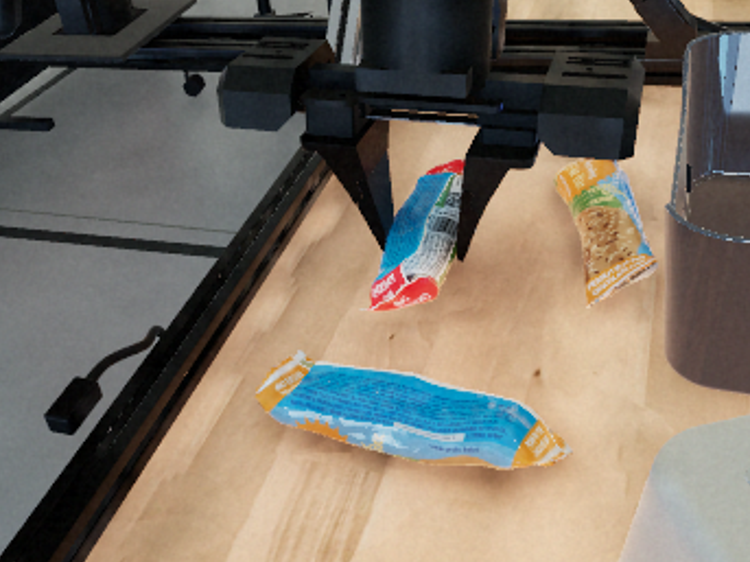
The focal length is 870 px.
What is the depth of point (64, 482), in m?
0.339
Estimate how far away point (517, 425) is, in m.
0.328
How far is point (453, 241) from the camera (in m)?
0.429
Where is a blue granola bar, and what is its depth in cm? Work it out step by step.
Position in the image: (355, 410)
Opposite edges: (266, 378), (563, 456)
Apparent size = sqrt((563 - 266)^2 + (456 - 378)^2) = 307 px
Physical size: about 12.3 cm
Distance from the camera = focal length * physical size / apparent size = 870 * 12.3 / 307 = 34.9 cm
